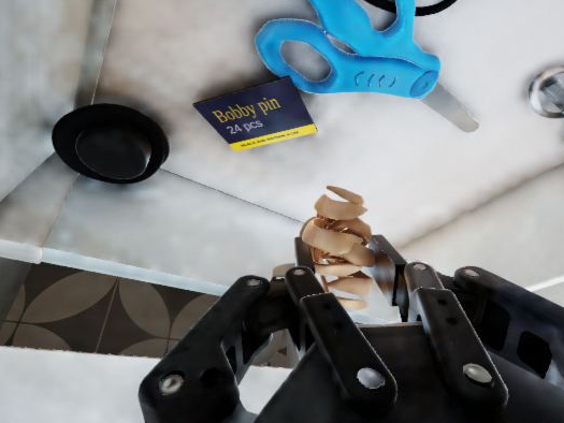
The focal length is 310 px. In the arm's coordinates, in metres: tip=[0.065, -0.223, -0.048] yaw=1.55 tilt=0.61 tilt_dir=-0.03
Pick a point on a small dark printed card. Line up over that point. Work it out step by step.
Small dark printed card: at (229, 113)
Going straight down, the gripper lands at: (336, 238)
Gap right in the image: about -0.056 m
Gap up in the image: about 0.055 m
Image right, in the arm's axes = (cos(yaw), sin(yaw)) = (cos(1.55), sin(1.55)) = (0.021, 1.000)
Image up, in the arm's axes = (-sin(yaw), cos(yaw)) = (-1.000, 0.021)
Move = gap right * image right + gap up * image up = -0.056 * (0.021, 1.000) + 0.055 * (-1.000, 0.021) = (-0.056, -0.055) m
Goal = tip + move = (0.065, -0.223) + (-0.056, -0.055) = (0.009, -0.278) m
Length of the move = sqrt((-0.056)^2 + (-0.055)^2) = 0.078 m
Lined up to begin with (within 0.02 m)? 0.078 >= 0.02, so no
